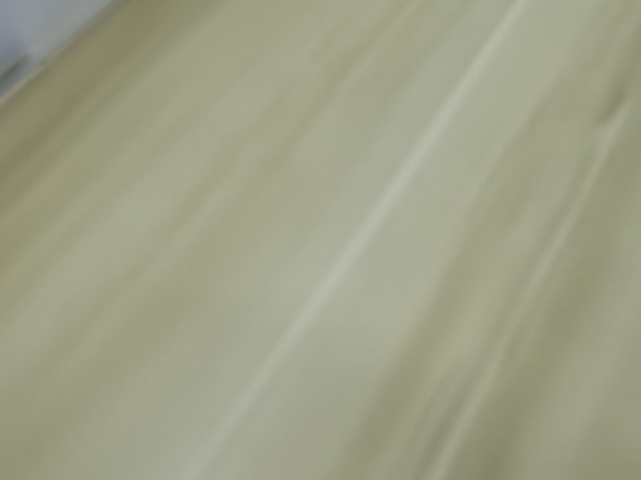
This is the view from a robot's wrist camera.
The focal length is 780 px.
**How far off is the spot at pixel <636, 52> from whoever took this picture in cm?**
~27.1 cm.

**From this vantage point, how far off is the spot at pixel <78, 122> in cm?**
~24.5 cm.

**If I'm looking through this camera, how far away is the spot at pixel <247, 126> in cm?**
~24.5 cm.

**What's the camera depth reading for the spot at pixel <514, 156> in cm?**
~23.9 cm.

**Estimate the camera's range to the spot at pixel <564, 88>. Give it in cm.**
~25.9 cm.

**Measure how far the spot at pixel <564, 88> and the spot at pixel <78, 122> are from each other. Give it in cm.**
~15.6 cm.

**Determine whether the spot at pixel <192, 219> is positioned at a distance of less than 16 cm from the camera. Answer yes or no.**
No.

